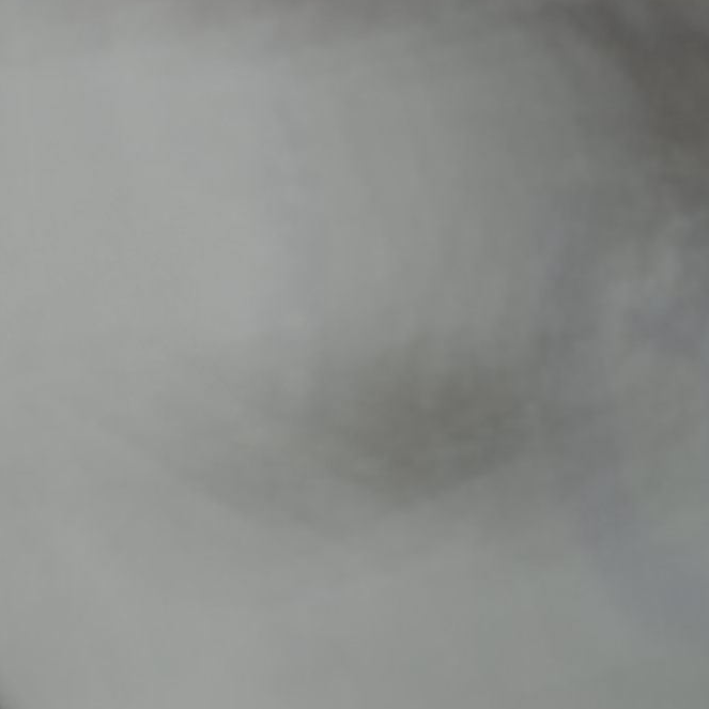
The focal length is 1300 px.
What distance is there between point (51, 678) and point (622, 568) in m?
0.142

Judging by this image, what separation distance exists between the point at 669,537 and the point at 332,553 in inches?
3.48

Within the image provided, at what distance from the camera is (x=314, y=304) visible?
331mm

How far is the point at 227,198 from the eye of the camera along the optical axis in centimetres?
33.4

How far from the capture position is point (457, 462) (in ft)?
1.076

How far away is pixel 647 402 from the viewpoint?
1.139 ft

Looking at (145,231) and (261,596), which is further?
(145,231)

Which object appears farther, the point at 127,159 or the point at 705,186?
the point at 705,186

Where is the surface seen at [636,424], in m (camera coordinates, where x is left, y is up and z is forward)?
(-0.073, -0.018, 0.344)

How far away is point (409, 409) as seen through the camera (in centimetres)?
32.9

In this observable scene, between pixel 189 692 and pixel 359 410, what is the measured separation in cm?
8.0

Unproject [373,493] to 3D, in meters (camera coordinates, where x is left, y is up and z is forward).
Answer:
(-0.005, -0.034, 0.320)

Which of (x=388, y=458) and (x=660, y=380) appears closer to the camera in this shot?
(x=388, y=458)

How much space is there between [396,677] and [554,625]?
0.042 m

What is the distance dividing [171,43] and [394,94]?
0.062 metres

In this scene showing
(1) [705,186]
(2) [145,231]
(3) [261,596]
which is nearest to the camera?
(3) [261,596]

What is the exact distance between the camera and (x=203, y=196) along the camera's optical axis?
333 millimetres

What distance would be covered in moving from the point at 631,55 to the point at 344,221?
0.106 metres

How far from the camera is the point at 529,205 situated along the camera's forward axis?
14.06 inches

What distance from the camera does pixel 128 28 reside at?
1.123 feet

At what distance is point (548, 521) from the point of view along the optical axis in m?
0.329

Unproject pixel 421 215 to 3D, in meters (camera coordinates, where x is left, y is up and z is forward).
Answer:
(-0.018, 0.037, 0.347)

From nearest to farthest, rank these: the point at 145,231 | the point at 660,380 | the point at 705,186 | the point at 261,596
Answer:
the point at 261,596
the point at 145,231
the point at 660,380
the point at 705,186
